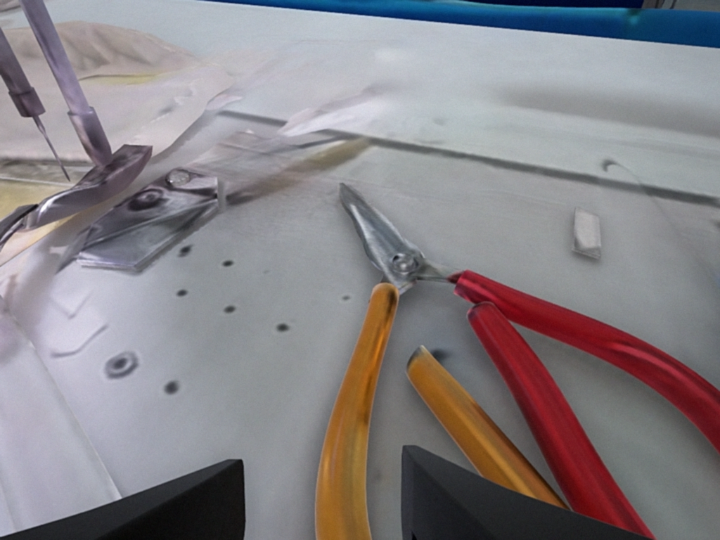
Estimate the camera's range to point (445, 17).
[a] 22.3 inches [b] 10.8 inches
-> [a]
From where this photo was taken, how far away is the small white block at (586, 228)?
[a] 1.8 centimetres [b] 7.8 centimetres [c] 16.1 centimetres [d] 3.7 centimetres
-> [c]
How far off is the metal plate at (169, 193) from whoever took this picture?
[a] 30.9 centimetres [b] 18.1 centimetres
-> [b]
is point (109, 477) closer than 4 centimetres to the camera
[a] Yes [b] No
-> [b]
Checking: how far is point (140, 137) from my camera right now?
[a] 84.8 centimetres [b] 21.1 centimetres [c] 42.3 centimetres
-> [b]
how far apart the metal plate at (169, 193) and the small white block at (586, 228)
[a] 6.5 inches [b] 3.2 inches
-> [a]
